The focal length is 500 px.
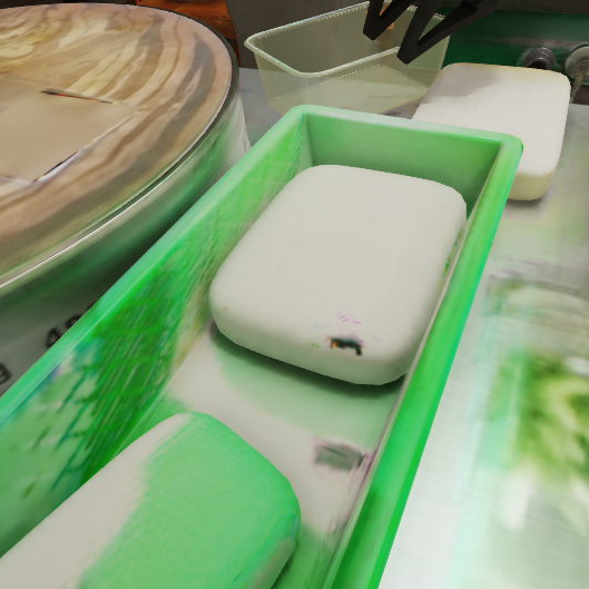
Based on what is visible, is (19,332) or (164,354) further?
(164,354)

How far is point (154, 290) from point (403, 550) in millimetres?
161

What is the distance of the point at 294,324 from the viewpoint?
24.1 centimetres

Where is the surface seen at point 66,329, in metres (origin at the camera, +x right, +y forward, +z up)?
(-0.112, 0.245, -0.017)

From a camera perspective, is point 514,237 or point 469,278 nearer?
point 469,278

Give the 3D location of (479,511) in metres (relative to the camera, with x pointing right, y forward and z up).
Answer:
(0.077, 0.207, -0.091)

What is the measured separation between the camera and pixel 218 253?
0.932ft

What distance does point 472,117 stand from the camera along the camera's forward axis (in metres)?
0.371

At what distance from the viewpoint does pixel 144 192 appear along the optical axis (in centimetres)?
24.8

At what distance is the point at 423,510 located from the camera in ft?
0.687

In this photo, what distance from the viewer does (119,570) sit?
6.70 inches

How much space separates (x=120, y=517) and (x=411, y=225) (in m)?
0.201

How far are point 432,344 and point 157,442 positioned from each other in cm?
11.8

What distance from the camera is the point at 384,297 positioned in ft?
0.795

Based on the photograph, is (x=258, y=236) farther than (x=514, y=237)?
No

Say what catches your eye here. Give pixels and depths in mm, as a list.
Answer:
- white tofu [330,306]: 243 mm

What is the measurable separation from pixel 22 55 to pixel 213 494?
39.6 centimetres

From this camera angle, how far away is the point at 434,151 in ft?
1.039
